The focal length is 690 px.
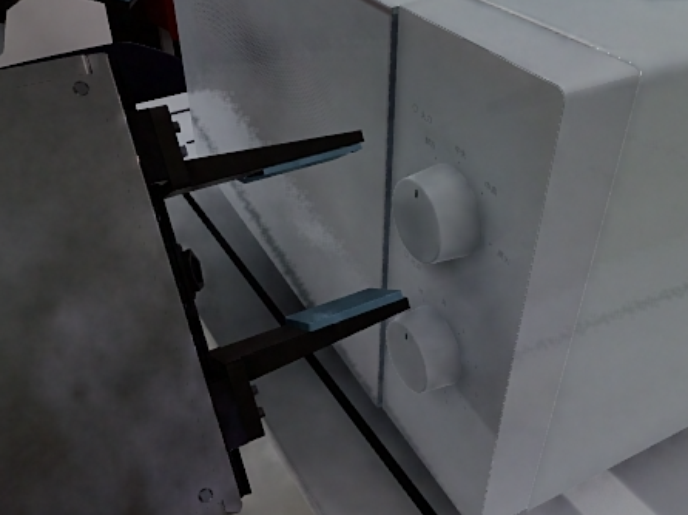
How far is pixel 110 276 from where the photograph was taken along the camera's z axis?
207 mm

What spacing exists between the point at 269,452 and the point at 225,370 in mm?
1180

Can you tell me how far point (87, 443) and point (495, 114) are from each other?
6.66 inches

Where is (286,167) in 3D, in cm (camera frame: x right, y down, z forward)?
(-2.0, -3.1, 23.6)

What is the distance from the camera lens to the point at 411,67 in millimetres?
276

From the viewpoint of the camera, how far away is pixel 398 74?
0.938ft

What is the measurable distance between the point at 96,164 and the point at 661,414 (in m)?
0.318

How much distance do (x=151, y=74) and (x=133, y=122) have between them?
1.596m

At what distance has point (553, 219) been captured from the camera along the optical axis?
0.774ft

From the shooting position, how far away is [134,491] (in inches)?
8.22

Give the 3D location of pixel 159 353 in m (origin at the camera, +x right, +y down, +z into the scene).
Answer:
(-0.057, 0.030, 0.212)

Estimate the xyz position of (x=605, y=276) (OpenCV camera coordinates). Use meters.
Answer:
(0.102, 0.007, 0.272)

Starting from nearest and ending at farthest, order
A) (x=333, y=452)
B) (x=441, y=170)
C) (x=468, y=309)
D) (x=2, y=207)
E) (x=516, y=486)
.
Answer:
(x=2, y=207)
(x=441, y=170)
(x=468, y=309)
(x=516, y=486)
(x=333, y=452)

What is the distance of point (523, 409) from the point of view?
11.79 inches

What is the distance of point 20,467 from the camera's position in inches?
7.75

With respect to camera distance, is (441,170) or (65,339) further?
(441,170)

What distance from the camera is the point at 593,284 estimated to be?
271mm

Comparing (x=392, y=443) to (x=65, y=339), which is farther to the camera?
(x=392, y=443)

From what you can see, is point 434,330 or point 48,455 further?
point 434,330

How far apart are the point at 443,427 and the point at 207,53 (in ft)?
1.112

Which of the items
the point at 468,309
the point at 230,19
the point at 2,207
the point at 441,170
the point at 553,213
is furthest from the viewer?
the point at 230,19

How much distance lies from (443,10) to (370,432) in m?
0.258

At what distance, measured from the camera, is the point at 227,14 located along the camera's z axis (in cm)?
45.5
